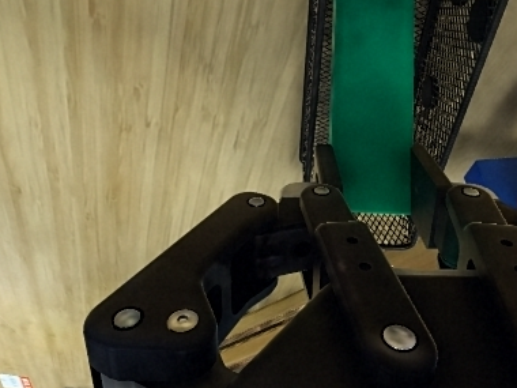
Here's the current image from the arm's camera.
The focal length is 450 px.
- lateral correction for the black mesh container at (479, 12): Right
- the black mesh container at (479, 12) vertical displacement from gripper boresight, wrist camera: 5.7 cm up
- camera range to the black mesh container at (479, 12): 15.8 cm
